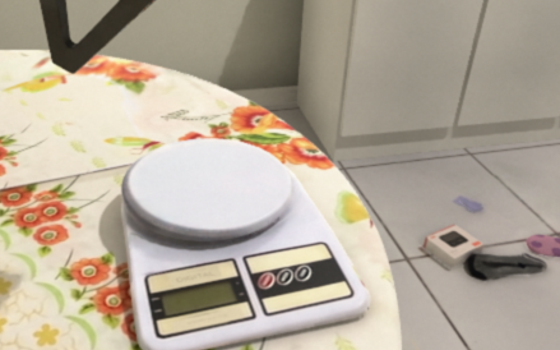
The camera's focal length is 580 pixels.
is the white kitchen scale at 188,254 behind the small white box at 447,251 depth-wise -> No
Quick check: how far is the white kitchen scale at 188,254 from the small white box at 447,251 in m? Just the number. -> 1.19
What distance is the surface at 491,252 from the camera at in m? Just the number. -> 1.56
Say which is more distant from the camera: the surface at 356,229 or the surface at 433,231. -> surface at 433,231
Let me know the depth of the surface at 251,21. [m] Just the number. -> 2.05
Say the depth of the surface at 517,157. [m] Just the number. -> 1.98
